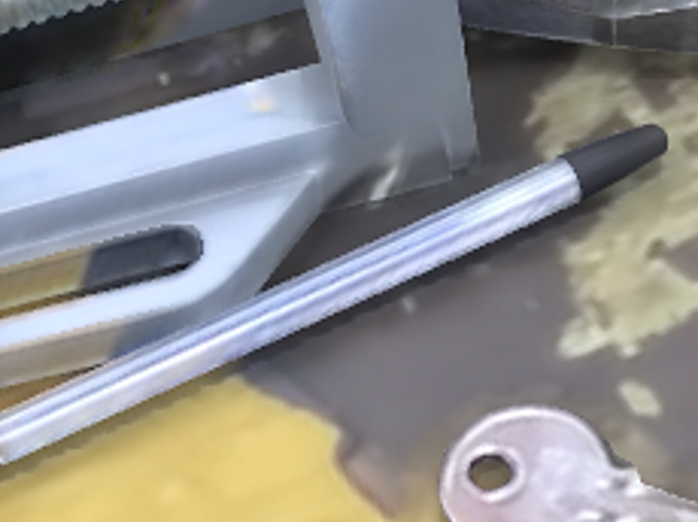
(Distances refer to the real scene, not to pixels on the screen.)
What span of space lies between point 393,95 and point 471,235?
25 mm

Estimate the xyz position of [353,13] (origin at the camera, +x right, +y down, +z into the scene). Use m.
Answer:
(0.000, -0.036, 0.185)

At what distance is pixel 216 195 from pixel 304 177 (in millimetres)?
14

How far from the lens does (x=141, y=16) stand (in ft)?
0.786

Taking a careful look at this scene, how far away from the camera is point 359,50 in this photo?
190mm

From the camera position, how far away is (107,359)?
19.5 cm

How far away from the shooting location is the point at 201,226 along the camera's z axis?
0.200 m

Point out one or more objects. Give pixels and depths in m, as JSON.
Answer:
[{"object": "silver pen", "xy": [235, 323], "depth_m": 0.188}, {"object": "silver key", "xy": [590, 493], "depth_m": 0.168}]

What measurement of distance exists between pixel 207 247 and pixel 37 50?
6.9cm

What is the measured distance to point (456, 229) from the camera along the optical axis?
0.637 ft

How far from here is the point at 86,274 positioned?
0.671ft

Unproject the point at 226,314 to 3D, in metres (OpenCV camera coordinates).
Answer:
(-0.019, 0.008, 0.189)

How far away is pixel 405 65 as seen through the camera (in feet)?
0.635

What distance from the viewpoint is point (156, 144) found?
8.01 inches
